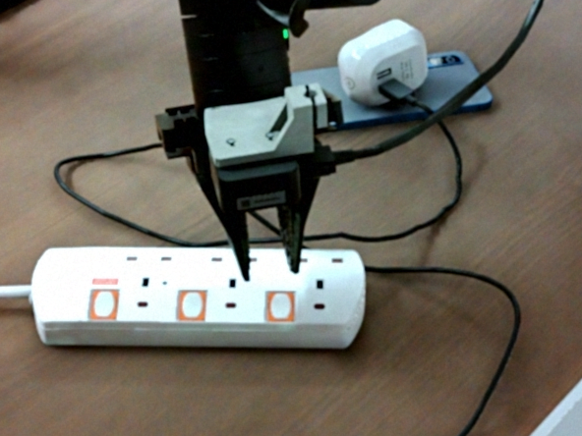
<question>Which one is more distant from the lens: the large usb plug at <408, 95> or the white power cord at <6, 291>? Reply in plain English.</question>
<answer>Of the large usb plug at <408, 95> and the white power cord at <6, 291>, the more distant from the viewpoint is the large usb plug.</answer>
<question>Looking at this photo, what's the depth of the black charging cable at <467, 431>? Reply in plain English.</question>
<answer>The black charging cable at <467, 431> is at a depth of 0.739 m.</answer>
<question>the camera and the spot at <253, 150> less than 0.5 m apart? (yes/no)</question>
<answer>No.</answer>
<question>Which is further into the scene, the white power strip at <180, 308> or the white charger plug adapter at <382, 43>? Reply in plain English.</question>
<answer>Seen from the camera, of the white power strip at <180, 308> and the white charger plug adapter at <382, 43> the further one is the white charger plug adapter.</answer>
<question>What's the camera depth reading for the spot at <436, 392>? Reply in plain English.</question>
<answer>The camera is separated from the spot at <436, 392> by 0.773 m.</answer>
